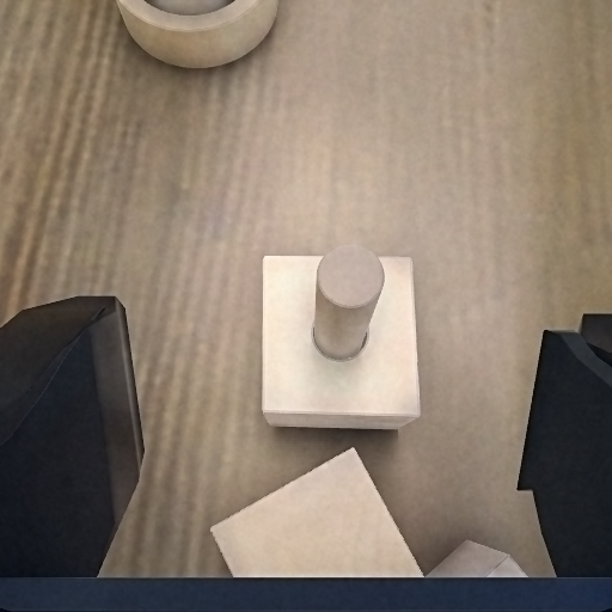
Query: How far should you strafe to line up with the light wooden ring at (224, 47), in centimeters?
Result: Left 2.3 centimeters
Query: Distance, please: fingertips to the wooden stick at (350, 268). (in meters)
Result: 0.015 meters
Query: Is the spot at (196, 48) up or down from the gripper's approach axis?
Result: Up
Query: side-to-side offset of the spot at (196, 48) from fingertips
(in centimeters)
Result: Left 3.0 centimeters
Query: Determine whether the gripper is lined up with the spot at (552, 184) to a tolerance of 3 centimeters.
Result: No
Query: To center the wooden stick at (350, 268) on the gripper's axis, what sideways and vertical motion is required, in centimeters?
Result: Right 0.3 centimeters / up 1.2 centimeters
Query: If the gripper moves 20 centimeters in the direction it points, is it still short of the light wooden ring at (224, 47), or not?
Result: No
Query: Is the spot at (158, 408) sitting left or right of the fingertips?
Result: Left
